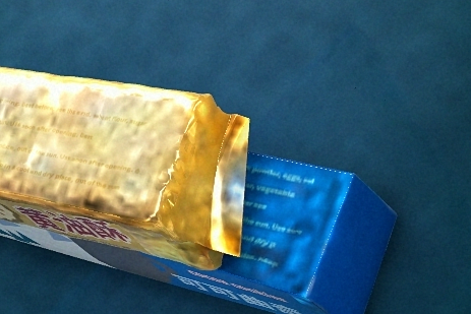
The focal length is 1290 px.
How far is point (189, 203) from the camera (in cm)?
48.0
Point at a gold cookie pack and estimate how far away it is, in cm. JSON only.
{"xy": [142, 141], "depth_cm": 48.7}
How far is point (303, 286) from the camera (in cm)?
47.5
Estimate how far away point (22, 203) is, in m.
0.51
